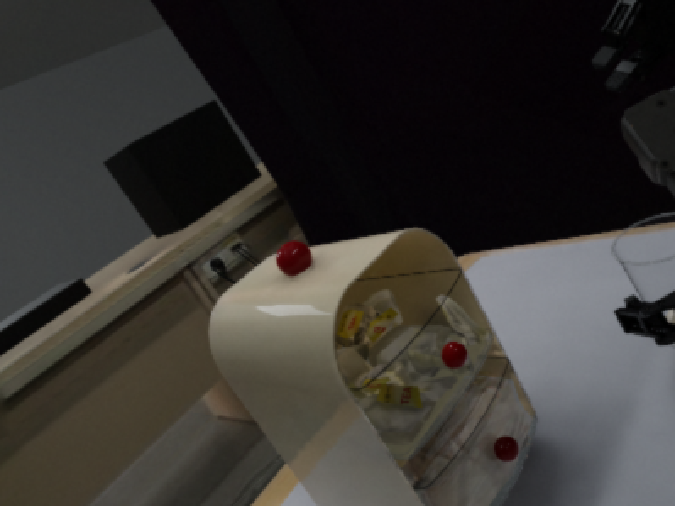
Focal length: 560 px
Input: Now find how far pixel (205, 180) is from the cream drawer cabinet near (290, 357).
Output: Approximately 191.8 centimeters
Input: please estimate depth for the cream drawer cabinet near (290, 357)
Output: Approximately 35.2 centimeters
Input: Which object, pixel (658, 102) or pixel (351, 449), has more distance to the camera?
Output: Pixel (351, 449)
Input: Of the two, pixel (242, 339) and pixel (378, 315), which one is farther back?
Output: Pixel (378, 315)
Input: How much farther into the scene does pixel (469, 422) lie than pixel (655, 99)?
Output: Approximately 10.0 centimeters
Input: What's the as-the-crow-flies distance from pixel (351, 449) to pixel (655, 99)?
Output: Approximately 27.4 centimeters
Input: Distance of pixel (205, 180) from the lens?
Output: Approximately 217.9 centimeters
